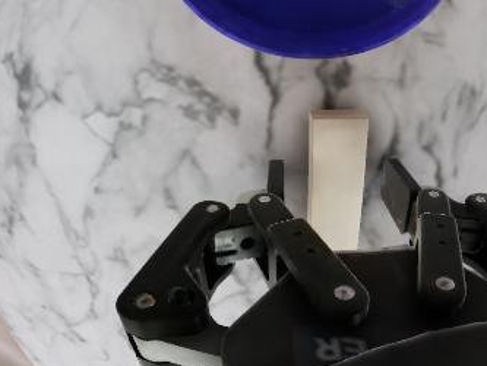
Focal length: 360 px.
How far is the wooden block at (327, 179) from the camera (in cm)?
17.0
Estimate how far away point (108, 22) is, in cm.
14.5
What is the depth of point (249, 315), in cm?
8.1
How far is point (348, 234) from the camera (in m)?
0.175
